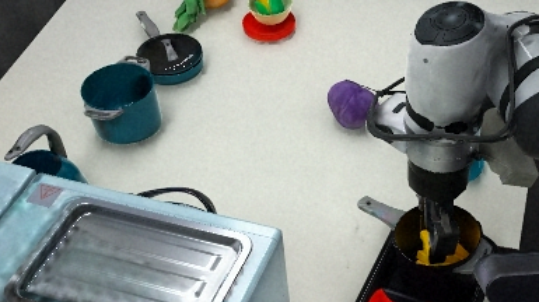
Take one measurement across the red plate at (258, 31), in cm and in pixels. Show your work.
Physical span ≈ 9.7 cm
Opposite edges: (242, 26), (295, 26)
Span in the image = 295 - 242 = 53 px
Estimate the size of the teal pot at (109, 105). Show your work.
Physical span ≈ 13.5 cm
Opposite edges: (110, 64), (130, 143)
Span in the image = √((130 - 110)² + (143 - 64)²) = 81 px
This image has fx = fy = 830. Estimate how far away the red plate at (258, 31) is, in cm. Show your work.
Distance = focal length · physical span / span in the image = 830 · 9.7 / 53 = 151.9 cm
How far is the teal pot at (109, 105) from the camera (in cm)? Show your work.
Distance = focal length · physical span / span in the image = 830 · 13.5 / 81 = 138.3 cm
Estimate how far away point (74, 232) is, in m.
0.945
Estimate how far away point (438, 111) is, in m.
0.861
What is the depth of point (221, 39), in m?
1.509
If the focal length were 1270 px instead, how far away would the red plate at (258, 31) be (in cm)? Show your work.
Distance = focal length · physical span / span in the image = 1270 · 9.7 / 53 = 232.4 cm
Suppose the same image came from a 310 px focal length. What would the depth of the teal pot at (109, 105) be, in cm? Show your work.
Distance = focal length · physical span / span in the image = 310 · 13.5 / 81 = 51.7 cm
